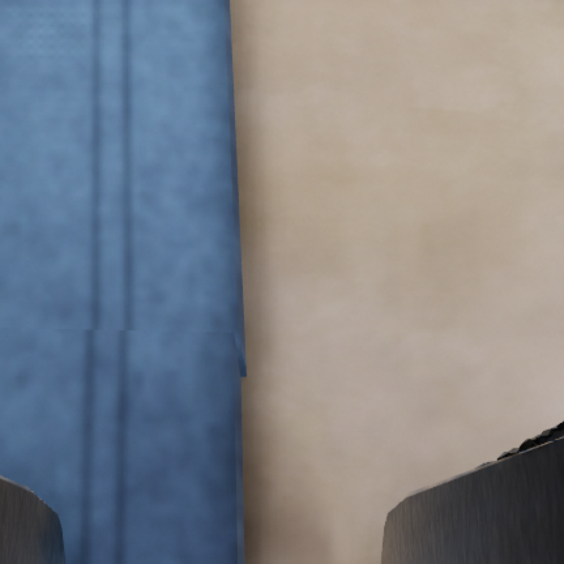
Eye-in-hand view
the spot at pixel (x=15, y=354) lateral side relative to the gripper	left
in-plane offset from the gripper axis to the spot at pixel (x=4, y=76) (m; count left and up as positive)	(+0.03, +0.02)
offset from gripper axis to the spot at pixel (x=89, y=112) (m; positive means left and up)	(+0.02, +0.02)
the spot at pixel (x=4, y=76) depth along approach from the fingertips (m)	0.05
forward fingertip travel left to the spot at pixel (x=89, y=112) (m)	0.05
